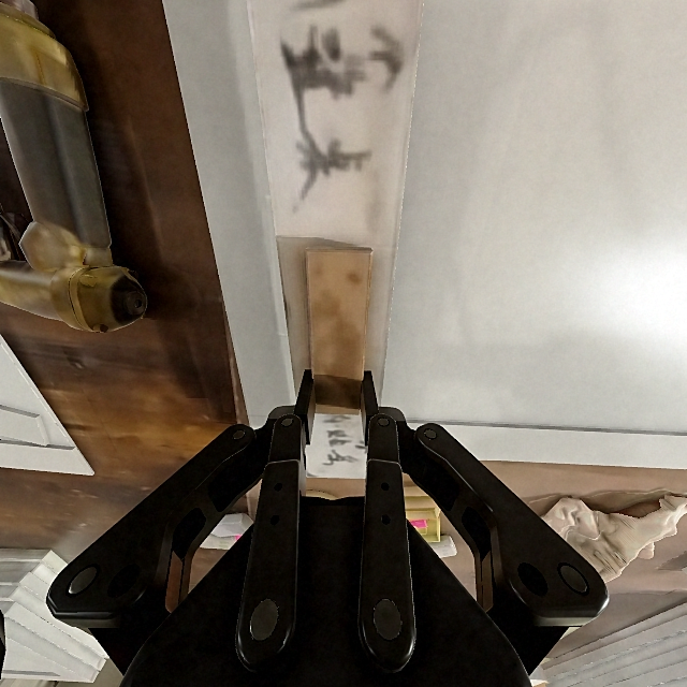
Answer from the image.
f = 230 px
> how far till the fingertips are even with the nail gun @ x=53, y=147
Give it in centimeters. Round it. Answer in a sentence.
In the gripper's forward direction, the gap from the tips to the nail gun @ x=53, y=147 measures 6 cm.
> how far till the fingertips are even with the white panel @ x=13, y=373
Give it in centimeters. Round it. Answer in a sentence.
In the gripper's forward direction, the gap from the tips to the white panel @ x=13, y=373 measures 8 cm.
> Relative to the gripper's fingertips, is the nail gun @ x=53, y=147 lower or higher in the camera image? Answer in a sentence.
In the camera image, the nail gun @ x=53, y=147 appears higher than the gripper's fingertips.
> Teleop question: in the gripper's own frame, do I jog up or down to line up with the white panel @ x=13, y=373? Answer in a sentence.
For pointing at the white panel @ x=13, y=373, the required vertical shift in the tool frame is down.
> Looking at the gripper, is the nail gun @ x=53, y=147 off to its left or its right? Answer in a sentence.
Relative to my fingers, the nail gun @ x=53, y=147 is on my left.
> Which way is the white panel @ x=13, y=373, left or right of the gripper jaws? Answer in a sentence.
The lateral correction needed for the white panel @ x=13, y=373 is to the left.
